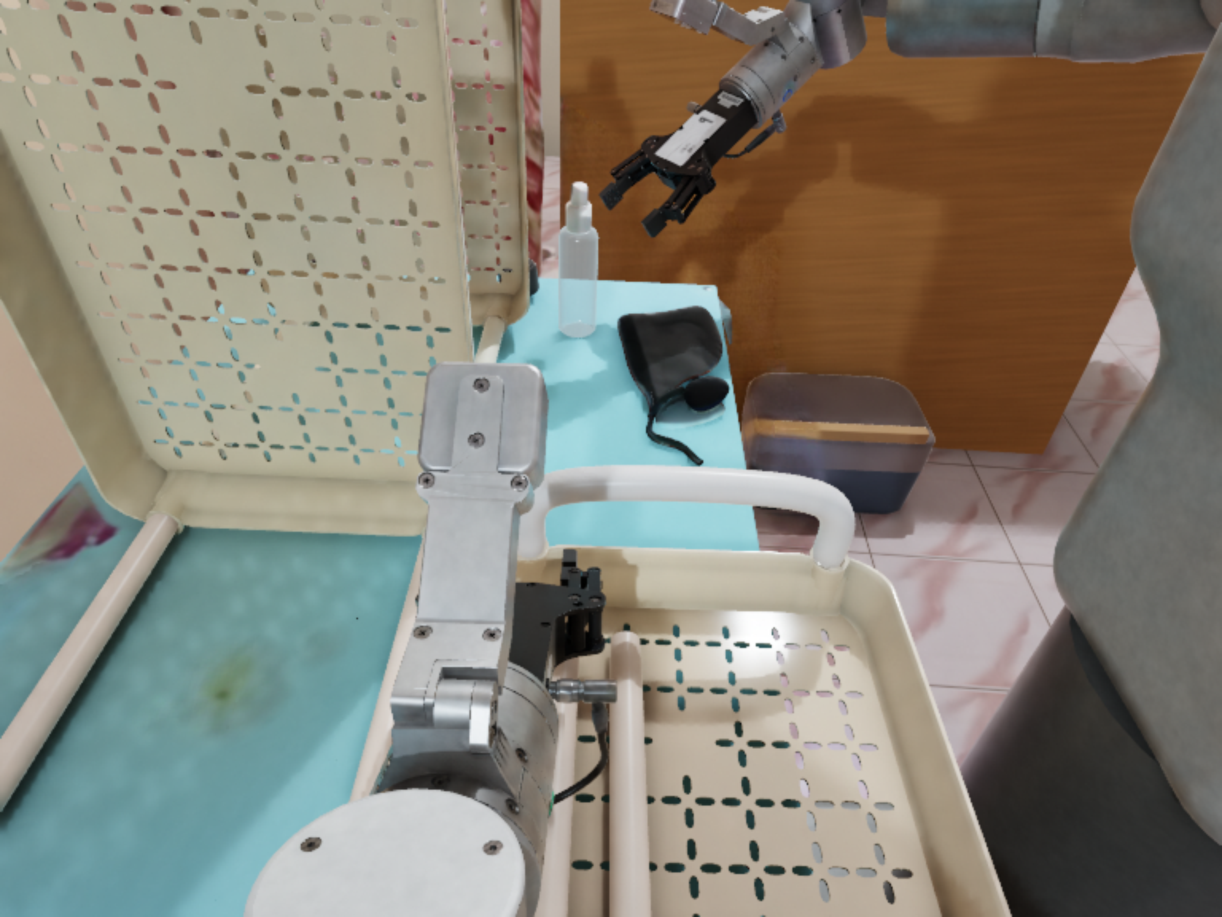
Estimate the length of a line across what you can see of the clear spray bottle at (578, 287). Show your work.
Real size ≈ 10.3 cm
Edge pixels: (578, 234), (578, 337)
Apparent size = 337 - 234 = 103 px
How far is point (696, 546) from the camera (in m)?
0.548
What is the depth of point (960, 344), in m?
1.652
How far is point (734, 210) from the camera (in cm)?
149.6
